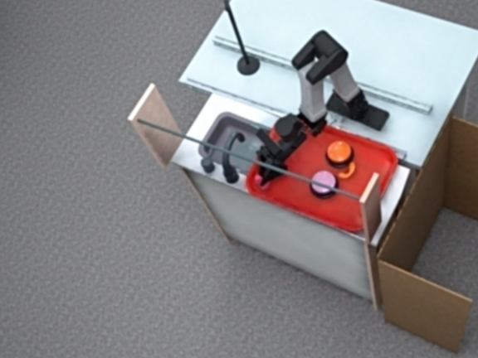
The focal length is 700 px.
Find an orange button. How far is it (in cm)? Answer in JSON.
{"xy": [336, 157], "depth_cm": 211.3}
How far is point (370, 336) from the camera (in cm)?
270.7
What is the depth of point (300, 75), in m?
1.871
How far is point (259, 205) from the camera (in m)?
2.281
